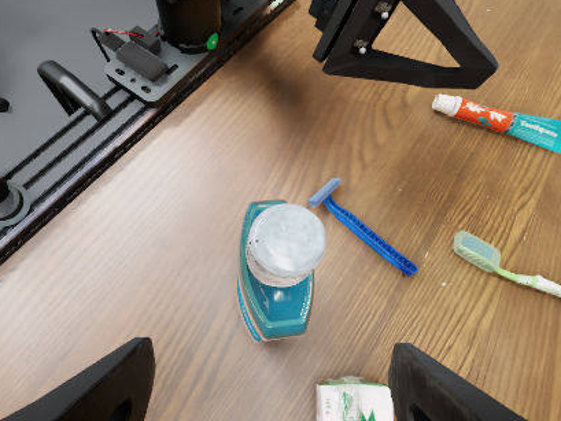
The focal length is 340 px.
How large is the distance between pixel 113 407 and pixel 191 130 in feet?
1.017

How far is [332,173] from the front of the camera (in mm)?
352

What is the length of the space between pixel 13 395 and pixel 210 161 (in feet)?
0.822

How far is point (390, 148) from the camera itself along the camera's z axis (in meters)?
0.372

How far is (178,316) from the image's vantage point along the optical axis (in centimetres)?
28.3

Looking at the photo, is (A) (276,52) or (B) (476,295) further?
(A) (276,52)

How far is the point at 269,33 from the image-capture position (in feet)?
1.357

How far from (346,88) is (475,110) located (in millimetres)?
137

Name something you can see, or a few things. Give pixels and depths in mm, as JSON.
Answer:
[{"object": "blue razor", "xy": [412, 268], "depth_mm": 318}]

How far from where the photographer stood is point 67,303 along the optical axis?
0.275 metres

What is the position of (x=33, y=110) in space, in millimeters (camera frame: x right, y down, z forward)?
(-886, -359, 1154)

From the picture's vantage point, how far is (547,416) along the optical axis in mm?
294

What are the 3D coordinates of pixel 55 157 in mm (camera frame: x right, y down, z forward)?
(-209, -50, 300)

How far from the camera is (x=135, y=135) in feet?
1.095

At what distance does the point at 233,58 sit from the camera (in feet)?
1.290

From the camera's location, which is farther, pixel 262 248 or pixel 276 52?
pixel 276 52

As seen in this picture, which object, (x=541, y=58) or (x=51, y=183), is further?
(x=541, y=58)

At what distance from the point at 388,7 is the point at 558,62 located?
42.5 cm
